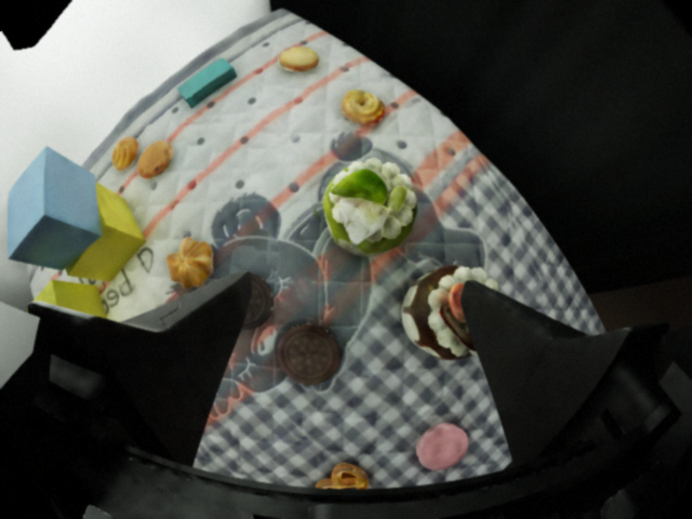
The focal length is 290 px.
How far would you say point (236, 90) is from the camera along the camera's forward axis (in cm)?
24.5

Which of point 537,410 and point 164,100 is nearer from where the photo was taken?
point 537,410

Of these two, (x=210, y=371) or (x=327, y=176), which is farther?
(x=327, y=176)

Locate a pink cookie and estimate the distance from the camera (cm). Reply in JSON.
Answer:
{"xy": [443, 454], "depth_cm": 19.0}

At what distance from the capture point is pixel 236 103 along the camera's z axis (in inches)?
9.55

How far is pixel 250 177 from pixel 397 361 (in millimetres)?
194

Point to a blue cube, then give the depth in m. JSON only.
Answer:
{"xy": [53, 182], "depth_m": 0.113}

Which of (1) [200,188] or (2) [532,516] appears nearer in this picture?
(2) [532,516]

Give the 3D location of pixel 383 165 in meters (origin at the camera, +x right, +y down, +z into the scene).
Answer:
(0.025, -0.063, 0.184)

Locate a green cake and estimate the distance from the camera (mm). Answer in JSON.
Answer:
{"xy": [369, 216], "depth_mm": 170}

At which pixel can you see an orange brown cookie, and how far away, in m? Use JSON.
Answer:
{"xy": [147, 168], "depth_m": 0.223}

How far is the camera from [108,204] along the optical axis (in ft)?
0.595

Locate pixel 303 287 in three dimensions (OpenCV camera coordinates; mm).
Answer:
(-33, 21, 216)

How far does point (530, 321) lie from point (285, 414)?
195 mm

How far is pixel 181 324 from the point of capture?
0.062 metres

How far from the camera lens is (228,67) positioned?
0.764 ft

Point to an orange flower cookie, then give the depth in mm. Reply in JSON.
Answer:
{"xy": [198, 258], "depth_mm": 207}

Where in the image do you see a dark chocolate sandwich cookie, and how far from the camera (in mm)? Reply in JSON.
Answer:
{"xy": [301, 349], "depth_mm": 202}

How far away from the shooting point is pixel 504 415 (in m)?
0.074

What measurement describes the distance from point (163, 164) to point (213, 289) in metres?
0.218

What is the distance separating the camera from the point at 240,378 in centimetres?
20.3

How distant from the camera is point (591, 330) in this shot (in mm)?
217

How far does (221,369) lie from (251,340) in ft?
0.434
